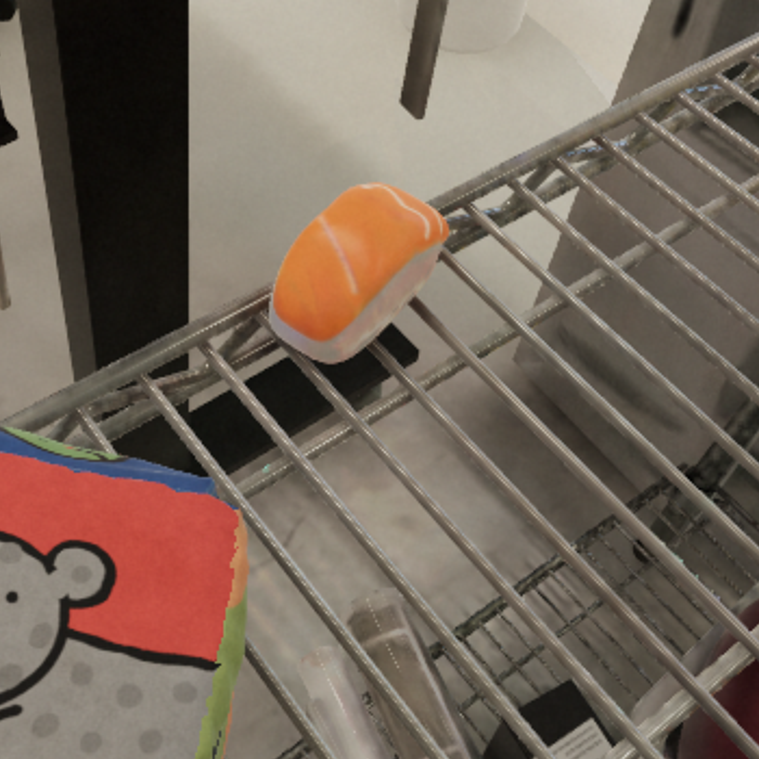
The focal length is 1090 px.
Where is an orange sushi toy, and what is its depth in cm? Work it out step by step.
Position in the image: (335, 313)
Opposite edges: (283, 340), (421, 201)
Apparent size = √((421 - 283)² + (340 - 201)²) = 196 px
Physical size ≈ 5.6 cm
Depth = focal length × physical size / apparent size = 1090 × 5.6 / 196 = 31.1 cm
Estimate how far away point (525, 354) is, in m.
1.19
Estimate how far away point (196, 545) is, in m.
0.18
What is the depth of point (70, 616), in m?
0.17
